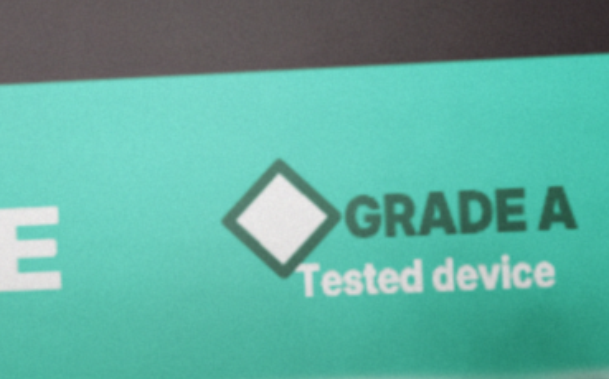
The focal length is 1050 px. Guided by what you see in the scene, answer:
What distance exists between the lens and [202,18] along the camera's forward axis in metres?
0.083

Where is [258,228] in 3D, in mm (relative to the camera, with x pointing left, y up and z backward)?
(4, -3, -83)

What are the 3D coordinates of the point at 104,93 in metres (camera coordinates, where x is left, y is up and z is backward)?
(0.016, 0.008, -0.083)

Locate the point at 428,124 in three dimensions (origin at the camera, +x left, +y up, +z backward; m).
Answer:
(-0.010, 0.005, -0.083)

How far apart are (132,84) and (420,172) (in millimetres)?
24

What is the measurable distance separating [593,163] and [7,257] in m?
0.047

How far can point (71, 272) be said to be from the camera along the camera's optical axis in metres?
0.084

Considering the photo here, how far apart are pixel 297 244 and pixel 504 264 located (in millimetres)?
16

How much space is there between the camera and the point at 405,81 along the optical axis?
0.083 meters

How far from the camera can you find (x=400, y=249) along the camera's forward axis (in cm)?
8.3

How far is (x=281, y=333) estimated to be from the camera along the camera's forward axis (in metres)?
0.083

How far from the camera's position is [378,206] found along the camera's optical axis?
0.083m

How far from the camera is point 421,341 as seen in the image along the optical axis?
83 millimetres

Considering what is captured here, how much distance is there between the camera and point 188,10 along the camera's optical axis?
0.083 metres

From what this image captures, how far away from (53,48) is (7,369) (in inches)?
1.02

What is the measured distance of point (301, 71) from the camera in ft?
0.272

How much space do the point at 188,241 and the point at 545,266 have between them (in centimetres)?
2.8
